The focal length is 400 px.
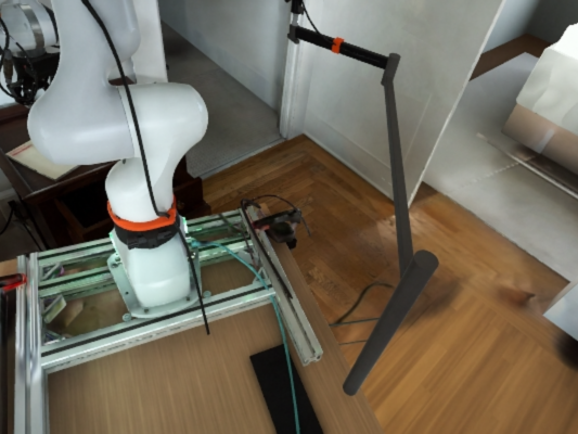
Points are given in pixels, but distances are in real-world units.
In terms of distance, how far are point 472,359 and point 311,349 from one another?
1130 mm

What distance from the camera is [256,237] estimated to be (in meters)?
0.908

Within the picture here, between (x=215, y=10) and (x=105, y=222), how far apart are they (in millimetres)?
2177

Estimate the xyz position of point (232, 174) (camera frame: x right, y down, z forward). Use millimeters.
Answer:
(-309, -237, 2217)

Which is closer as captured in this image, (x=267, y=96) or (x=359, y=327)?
(x=359, y=327)

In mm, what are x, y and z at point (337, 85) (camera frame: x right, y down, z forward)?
(266, -714, 2142)

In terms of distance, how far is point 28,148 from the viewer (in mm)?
1200

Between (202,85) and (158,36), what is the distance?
1.310 metres

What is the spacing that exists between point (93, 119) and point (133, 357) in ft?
1.458

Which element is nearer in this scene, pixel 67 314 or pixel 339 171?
pixel 67 314

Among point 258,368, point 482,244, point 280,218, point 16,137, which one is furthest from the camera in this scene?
point 482,244

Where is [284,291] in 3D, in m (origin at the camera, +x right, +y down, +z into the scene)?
(-0.009, 0.161, 0.865)

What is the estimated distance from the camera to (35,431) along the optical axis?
635mm

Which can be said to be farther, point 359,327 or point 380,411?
point 359,327

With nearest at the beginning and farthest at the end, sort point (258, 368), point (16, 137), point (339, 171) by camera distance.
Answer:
1. point (258, 368)
2. point (16, 137)
3. point (339, 171)

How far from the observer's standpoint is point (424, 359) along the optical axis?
5.181ft

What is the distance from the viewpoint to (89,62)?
0.564 metres

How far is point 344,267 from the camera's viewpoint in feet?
6.089

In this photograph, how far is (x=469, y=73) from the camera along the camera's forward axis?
5.162ft

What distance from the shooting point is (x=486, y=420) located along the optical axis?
56.60 inches

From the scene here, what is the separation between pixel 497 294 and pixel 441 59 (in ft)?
3.616

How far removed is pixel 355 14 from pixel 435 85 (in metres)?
0.526

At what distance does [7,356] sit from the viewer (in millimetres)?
728
